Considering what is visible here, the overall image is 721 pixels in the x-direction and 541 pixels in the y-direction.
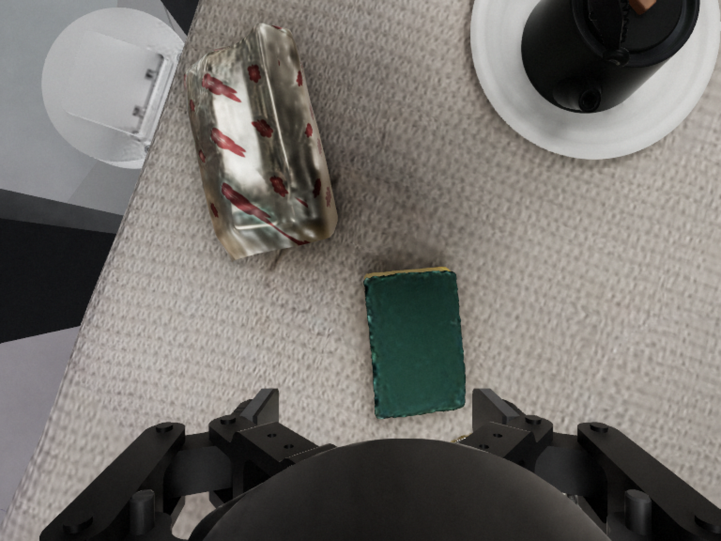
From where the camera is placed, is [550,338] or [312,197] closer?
[312,197]

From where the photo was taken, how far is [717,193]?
301 millimetres

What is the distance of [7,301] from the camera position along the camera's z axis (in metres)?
0.423

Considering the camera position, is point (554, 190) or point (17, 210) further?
point (17, 210)

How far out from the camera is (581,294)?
301 mm

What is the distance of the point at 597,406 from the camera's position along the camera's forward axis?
302 millimetres

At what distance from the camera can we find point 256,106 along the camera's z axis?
0.258 meters

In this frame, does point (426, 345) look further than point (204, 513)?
No

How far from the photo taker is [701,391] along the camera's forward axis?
0.993 ft

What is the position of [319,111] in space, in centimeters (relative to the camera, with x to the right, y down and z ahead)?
(-3.0, -11.8, 29.7)

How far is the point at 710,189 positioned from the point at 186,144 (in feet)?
1.281

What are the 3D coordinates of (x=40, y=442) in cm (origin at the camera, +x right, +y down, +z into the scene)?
(-23.6, 12.7, 29.7)

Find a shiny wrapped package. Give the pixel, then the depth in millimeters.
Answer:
(253, 100), 258 millimeters

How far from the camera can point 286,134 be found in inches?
10.13

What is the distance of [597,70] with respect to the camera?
251 millimetres

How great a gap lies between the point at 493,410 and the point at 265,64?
238mm

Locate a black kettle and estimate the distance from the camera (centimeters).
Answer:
(551, 47), 26.3 centimeters

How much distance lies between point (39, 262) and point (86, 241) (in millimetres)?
67

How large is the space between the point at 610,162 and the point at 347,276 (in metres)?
0.214
